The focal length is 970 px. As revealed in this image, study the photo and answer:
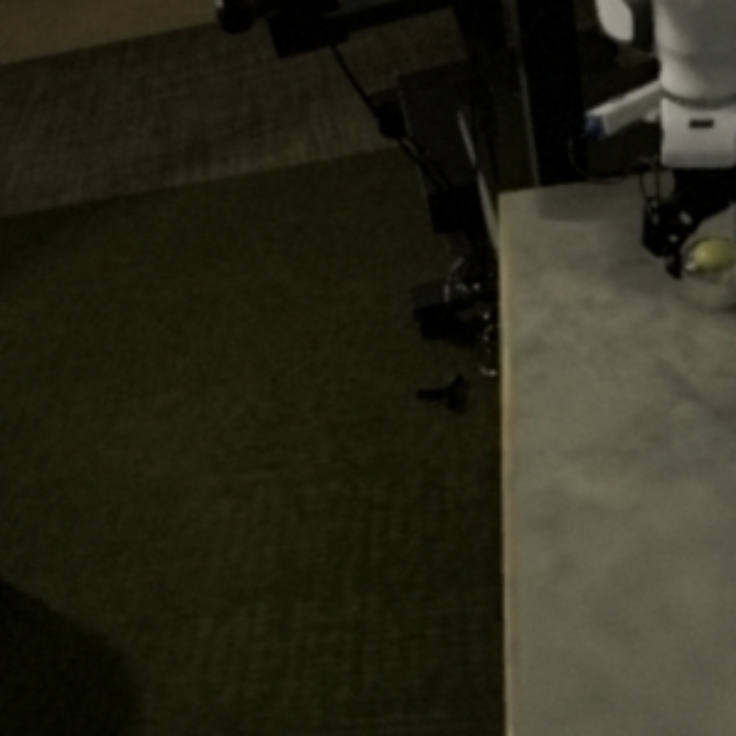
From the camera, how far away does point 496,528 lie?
4.672 feet

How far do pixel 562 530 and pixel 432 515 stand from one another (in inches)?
24.15

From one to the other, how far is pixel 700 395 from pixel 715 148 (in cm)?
24.2

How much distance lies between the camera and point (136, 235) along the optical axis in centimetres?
225.8

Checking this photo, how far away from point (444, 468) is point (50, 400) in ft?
2.694

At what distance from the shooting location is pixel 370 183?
7.179ft

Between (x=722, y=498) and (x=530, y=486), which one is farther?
(x=530, y=486)

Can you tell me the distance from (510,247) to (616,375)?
262 millimetres

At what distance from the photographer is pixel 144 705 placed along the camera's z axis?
1.351 metres

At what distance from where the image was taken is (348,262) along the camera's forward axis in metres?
1.993

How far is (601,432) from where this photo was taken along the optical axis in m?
0.938

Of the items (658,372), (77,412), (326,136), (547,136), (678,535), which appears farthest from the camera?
(326,136)

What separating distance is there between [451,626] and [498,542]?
0.150m

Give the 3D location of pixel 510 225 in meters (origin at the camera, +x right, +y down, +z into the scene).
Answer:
(0.180, -0.179, 1.216)

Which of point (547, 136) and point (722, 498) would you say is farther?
point (547, 136)

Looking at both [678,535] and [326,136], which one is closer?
[678,535]

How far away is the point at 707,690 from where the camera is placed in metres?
0.727

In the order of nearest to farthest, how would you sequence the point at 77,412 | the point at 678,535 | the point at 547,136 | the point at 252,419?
1. the point at 678,535
2. the point at 547,136
3. the point at 252,419
4. the point at 77,412

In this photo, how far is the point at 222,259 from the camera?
2.105 m

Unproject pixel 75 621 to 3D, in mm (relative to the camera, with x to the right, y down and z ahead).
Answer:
(-446, 387, 1488)

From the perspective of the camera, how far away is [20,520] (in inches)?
65.92

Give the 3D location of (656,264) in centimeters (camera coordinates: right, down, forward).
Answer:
(33.0, -11.8, 109.8)

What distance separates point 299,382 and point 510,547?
3.084 ft
